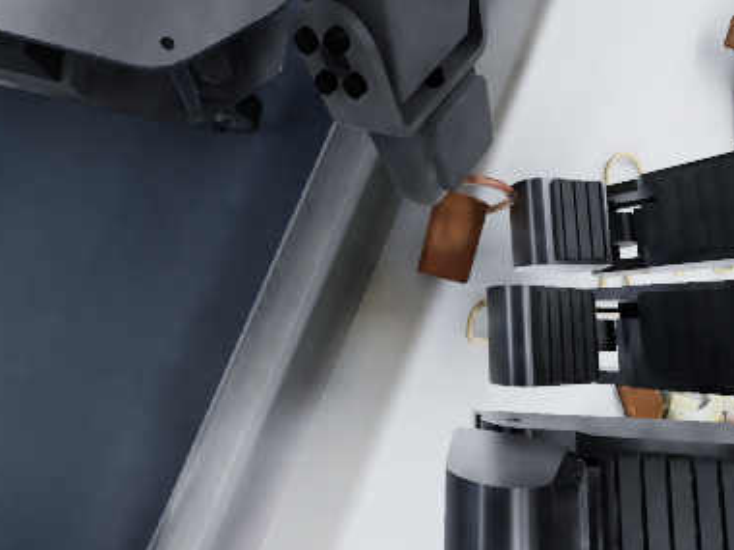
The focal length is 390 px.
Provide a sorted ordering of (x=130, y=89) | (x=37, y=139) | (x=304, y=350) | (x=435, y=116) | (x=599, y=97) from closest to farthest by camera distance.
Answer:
(x=435, y=116)
(x=304, y=350)
(x=599, y=97)
(x=130, y=89)
(x=37, y=139)

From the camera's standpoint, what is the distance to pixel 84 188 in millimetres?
743

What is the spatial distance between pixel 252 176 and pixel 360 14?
0.811m

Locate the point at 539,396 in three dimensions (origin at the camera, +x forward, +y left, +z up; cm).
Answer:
(14.2, -6.6, -4.6)

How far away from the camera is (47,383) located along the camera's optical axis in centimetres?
74.2

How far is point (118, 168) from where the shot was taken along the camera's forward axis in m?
0.756

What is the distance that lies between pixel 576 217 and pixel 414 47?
0.059 metres

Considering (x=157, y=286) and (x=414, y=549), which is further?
(x=157, y=286)

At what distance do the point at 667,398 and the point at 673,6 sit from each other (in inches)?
6.37

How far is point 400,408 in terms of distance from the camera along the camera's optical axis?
0.418 ft

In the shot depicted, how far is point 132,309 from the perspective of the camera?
30.38 inches

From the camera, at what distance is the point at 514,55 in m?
0.133

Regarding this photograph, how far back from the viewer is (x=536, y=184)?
0.097 m

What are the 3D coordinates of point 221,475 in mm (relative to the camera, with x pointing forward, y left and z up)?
(150, 54, -76)

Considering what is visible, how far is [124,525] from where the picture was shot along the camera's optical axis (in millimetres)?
784

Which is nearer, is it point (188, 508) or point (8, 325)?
point (188, 508)

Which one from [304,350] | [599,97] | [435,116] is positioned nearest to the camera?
[435,116]

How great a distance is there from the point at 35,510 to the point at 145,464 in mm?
184

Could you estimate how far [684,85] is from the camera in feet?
0.511

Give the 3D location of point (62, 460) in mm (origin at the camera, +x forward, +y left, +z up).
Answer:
(753, 558, -343)

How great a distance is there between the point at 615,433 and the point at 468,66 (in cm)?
7.3

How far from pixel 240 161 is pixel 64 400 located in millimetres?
554

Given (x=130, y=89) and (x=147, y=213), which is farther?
(x=147, y=213)
